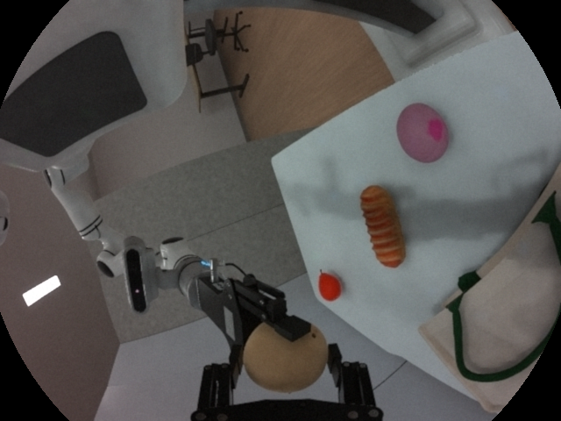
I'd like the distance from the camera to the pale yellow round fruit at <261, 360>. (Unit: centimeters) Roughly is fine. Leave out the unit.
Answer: 10
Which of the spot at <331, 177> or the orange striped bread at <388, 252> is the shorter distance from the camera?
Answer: orange striped bread at <388, 252>
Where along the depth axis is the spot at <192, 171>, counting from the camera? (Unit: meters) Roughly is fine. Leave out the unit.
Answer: 1.01
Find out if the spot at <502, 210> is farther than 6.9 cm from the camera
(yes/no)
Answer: Yes.
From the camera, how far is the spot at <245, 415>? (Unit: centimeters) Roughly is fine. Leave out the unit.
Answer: 6
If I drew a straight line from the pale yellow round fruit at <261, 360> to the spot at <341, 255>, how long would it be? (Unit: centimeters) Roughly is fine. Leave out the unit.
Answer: 44
